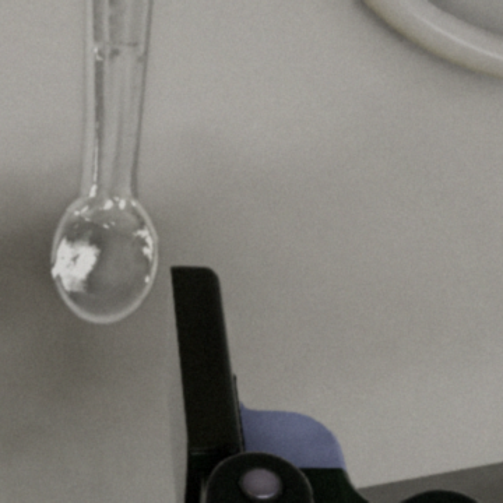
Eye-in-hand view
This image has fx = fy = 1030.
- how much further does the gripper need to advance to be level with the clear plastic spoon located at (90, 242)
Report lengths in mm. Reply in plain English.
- Estimated 84 mm.
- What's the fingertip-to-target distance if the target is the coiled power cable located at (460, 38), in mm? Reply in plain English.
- Distance is 107 mm.
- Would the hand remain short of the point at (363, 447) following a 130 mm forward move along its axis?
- No
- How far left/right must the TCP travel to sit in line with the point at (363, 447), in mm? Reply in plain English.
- About 79 mm right, I think.
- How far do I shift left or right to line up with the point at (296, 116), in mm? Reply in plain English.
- It's 47 mm right.
